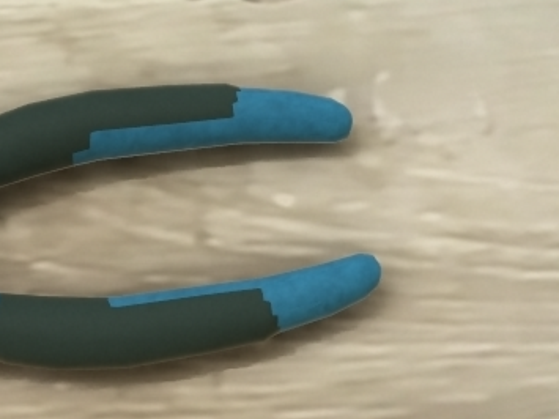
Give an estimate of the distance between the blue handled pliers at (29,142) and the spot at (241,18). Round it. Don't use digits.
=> Six centimetres
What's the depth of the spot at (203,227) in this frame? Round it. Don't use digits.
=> Twenty-five centimetres
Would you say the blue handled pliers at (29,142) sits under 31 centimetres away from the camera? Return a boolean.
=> True
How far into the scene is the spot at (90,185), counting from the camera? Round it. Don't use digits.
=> Twenty-five centimetres
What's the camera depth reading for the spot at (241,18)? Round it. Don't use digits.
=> Twenty-six centimetres
